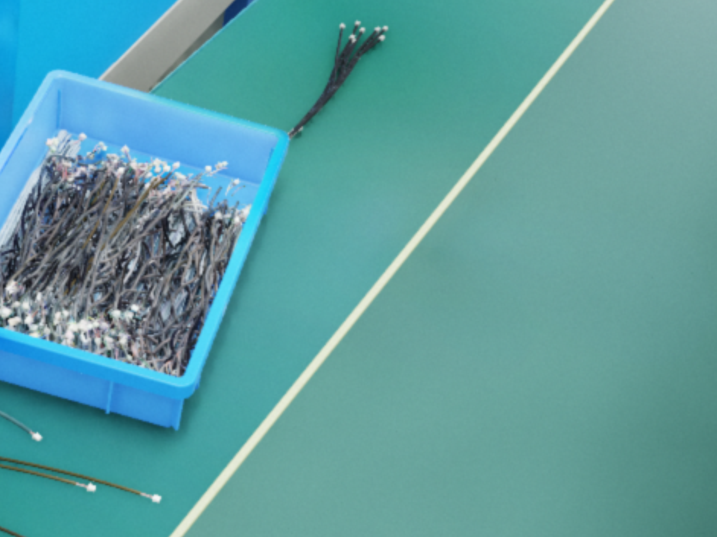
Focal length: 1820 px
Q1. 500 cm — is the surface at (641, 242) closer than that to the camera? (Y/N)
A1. Y

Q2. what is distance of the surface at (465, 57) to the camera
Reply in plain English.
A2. From the lens, the surface at (465, 57) is about 239 cm away.

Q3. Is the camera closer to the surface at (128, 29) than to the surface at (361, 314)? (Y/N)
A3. N

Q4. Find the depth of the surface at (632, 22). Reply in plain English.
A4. The surface at (632, 22) lies at roughly 253 cm from the camera.

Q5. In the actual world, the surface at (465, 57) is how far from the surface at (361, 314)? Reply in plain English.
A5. The distance of the surface at (465, 57) from the surface at (361, 314) is about 55 cm.

